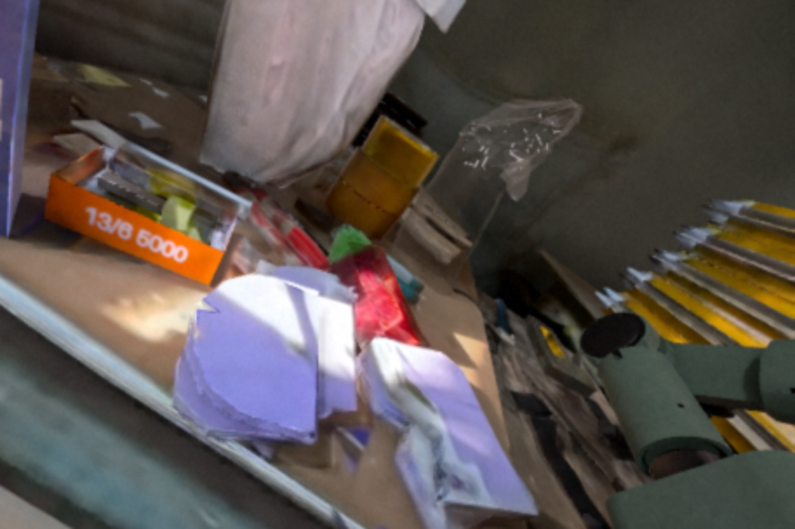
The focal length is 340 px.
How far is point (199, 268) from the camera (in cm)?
20.4
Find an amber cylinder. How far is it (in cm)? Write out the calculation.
Pixel: (376, 199)
Opposite edges: (338, 175), (400, 218)
Apparent span = √((400 − 338)² + (218 − 175)²) = 75 px
Physical span ≈ 9.4 cm
Depth = focal length × physical span / apparent span = 340 × 9.4 / 75 = 42.6 cm
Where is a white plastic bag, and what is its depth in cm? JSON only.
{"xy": [303, 98], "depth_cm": 32.0}
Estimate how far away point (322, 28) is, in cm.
29.1
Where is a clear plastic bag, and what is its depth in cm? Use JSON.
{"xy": [463, 202], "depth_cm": 33.2}
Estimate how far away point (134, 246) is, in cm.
19.3
